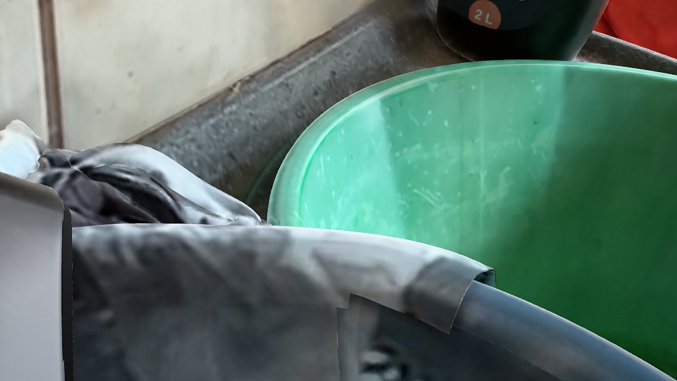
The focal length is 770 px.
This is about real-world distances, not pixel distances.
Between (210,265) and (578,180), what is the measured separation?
43.3cm

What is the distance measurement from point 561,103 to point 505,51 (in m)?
0.054

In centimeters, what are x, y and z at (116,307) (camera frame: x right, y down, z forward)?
(-4.9, 2.6, 17.0)

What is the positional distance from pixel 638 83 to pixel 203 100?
315 millimetres

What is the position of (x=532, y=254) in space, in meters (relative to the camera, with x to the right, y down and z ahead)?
(0.141, 0.047, 0.557)

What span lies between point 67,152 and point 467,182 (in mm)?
295

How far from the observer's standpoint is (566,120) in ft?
1.758

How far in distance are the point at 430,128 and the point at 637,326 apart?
0.241 metres

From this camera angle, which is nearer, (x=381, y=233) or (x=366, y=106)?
(x=366, y=106)

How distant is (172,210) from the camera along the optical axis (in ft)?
0.923

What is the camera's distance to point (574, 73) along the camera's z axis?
1.732ft

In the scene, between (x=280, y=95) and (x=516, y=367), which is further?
(x=280, y=95)

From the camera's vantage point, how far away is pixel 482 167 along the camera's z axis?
0.518 meters

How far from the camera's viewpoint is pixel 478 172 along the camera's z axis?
1.699 ft

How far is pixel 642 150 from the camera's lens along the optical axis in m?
0.550

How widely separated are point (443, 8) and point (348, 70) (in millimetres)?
121

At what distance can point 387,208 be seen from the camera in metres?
0.459

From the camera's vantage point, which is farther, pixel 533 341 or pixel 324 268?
pixel 324 268

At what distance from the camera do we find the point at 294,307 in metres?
0.164

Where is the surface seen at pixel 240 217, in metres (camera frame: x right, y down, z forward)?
(-0.036, 0.010, 0.285)

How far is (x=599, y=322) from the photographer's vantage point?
0.581 metres

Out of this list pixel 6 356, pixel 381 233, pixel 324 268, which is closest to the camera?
pixel 6 356

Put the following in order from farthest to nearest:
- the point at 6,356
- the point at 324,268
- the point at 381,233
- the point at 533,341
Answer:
1. the point at 381,233
2. the point at 324,268
3. the point at 533,341
4. the point at 6,356
